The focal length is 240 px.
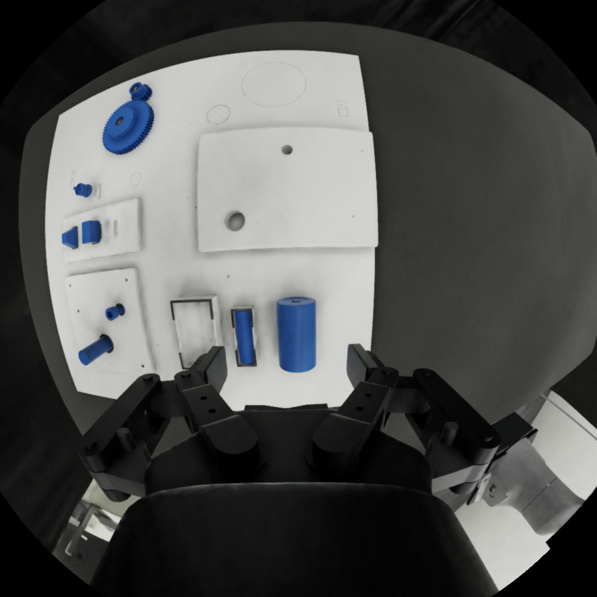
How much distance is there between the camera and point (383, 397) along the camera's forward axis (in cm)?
7.7

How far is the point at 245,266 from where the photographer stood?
0.680 ft

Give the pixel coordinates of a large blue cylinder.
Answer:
(295, 332)

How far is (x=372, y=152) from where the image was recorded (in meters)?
0.178

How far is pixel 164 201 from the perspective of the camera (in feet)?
0.620

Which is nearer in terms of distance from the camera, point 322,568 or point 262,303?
point 322,568

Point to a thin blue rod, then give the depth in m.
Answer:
(243,341), 0.207 m

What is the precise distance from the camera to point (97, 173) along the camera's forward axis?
173 mm

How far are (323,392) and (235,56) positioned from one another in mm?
366

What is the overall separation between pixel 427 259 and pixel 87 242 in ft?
1.099

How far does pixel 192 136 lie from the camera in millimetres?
177

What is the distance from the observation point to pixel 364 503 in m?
0.022

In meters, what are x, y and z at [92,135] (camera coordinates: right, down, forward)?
(-0.232, -0.184, 0.161)

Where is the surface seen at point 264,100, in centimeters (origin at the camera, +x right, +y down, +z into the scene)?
(-3.2, -18.4, 17.4)

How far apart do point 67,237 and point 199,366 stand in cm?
21.3

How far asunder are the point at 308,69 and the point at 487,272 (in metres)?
0.298

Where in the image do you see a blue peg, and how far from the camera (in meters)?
[85,358], 0.166 meters

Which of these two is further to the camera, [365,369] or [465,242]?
[465,242]

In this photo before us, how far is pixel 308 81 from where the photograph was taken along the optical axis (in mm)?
171
